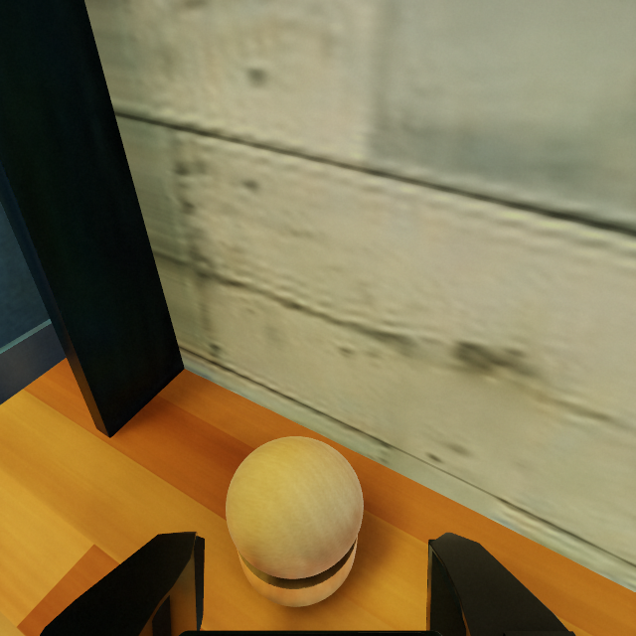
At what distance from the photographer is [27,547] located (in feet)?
0.530

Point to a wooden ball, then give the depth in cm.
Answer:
(293, 532), 12.3 cm

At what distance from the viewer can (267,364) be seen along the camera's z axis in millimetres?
186

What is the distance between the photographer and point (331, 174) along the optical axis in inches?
4.67

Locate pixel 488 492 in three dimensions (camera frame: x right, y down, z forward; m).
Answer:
(0.060, 0.061, 0.160)

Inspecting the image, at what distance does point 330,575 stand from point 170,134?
142mm

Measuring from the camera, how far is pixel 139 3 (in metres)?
0.118

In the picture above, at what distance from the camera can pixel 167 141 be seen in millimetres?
142

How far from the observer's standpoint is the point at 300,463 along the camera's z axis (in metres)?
0.131

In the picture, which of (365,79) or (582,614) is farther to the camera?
(582,614)

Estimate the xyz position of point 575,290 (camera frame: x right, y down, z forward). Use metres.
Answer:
(0.058, -0.006, 0.103)

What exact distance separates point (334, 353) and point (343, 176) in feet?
0.212

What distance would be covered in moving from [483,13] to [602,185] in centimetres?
3.9

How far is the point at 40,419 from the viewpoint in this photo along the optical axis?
0.202 metres

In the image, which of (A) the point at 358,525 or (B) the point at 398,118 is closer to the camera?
(B) the point at 398,118

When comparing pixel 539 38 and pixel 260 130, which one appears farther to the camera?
pixel 260 130

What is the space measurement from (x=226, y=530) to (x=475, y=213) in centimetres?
13.7

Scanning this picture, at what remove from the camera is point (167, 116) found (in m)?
0.136
